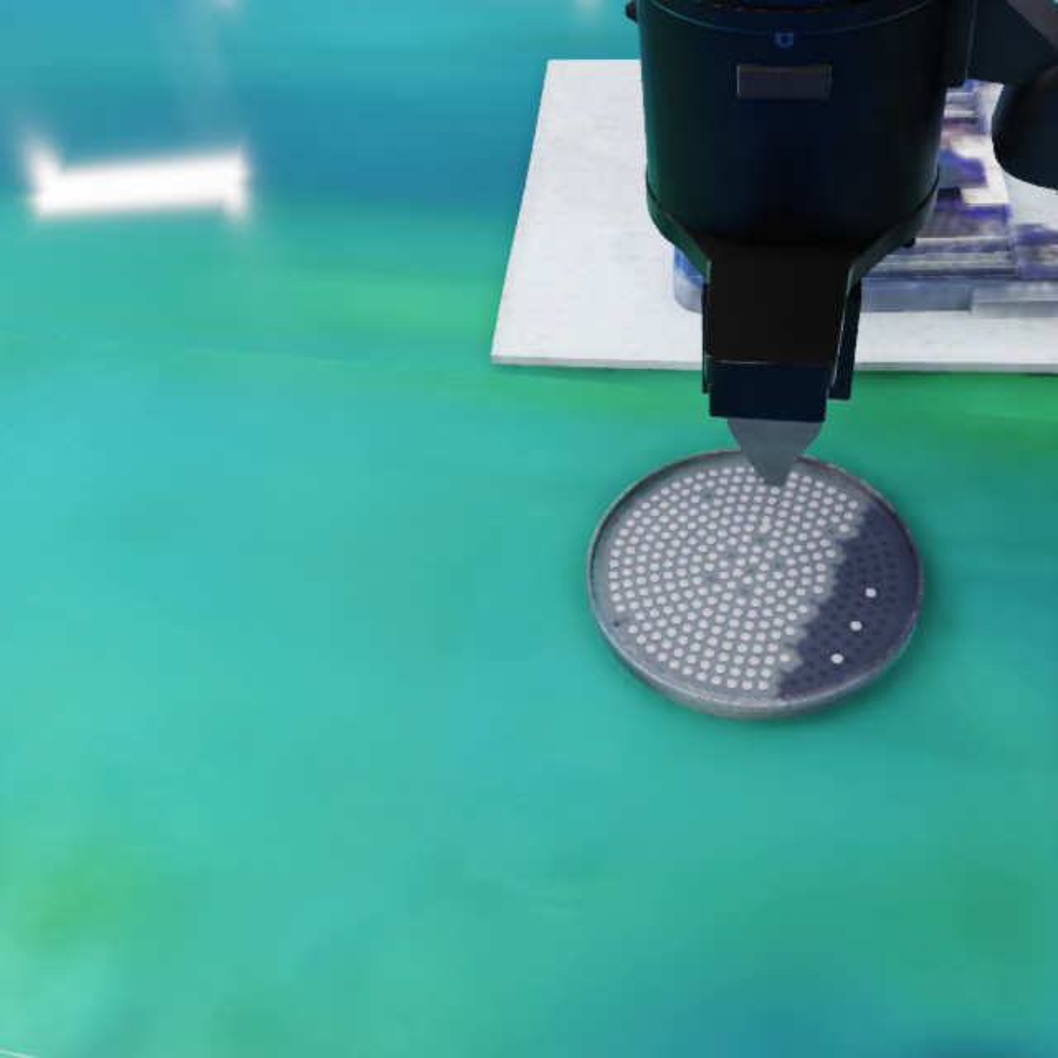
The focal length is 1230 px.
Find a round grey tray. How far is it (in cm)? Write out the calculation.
Position in the image: (743, 637)
Edges: (585, 566), (922, 602)
Apparent span = √((922 - 585)² + (602 - 566)²) = 339 px
Real span ≈ 10.1 cm
Depth = focal length · real span / apparent span = 1230 · 10.1 / 339 = 36.6 cm
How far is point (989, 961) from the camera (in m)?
0.297
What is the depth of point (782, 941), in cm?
30.5
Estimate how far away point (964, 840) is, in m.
0.317
